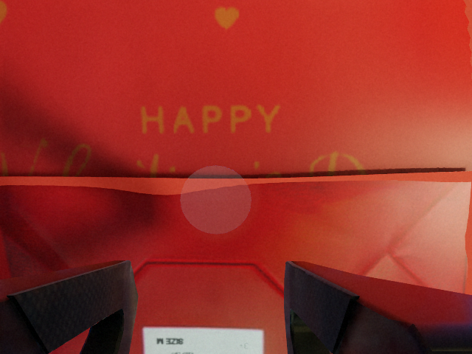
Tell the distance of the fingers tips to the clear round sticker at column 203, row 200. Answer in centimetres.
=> 4.5 cm
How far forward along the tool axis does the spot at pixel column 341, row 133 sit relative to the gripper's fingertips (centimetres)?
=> 5.4 cm
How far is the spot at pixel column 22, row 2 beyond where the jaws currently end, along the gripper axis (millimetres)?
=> 61 mm
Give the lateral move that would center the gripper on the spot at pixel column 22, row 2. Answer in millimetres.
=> Left: 64 mm
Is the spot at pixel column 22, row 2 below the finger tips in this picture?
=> No
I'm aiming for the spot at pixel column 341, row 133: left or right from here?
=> Right
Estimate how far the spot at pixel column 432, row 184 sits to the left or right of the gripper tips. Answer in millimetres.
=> Right: 72 mm
